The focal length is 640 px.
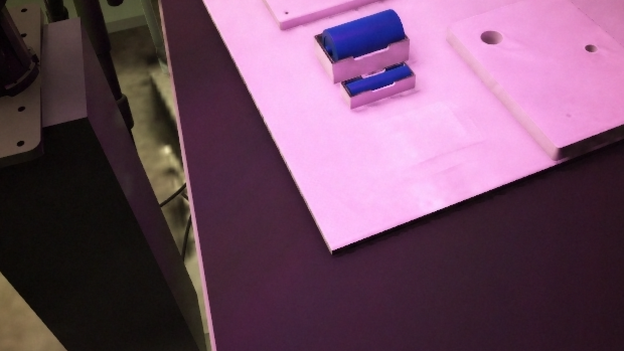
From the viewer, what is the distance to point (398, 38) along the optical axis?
502mm

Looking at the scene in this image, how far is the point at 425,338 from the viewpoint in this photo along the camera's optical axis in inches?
14.61

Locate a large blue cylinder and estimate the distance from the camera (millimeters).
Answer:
[363, 29], 495 millimeters

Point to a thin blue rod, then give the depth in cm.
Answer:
(377,81), 48.4 cm

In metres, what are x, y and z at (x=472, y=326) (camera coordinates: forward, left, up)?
(0.374, -0.093, -0.088)

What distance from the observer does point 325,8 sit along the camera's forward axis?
21.85 inches

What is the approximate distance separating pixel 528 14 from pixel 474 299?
25.9 centimetres

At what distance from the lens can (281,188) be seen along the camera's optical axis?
0.450 meters

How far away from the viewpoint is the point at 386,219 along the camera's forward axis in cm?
41.9

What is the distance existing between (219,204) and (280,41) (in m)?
0.171

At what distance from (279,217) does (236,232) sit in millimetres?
31

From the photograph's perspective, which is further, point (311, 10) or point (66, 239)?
point (66, 239)

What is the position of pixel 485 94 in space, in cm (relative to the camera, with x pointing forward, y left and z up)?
(48.7, -13.2, 6.2)

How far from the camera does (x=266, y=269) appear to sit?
409 mm

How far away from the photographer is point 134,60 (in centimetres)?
175.3

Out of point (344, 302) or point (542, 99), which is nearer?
point (344, 302)

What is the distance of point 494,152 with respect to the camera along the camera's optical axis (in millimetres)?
449

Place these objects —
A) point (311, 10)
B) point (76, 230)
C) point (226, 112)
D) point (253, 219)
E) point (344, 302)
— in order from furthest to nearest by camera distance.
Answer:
point (76, 230), point (311, 10), point (226, 112), point (253, 219), point (344, 302)

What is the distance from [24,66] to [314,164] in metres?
0.262
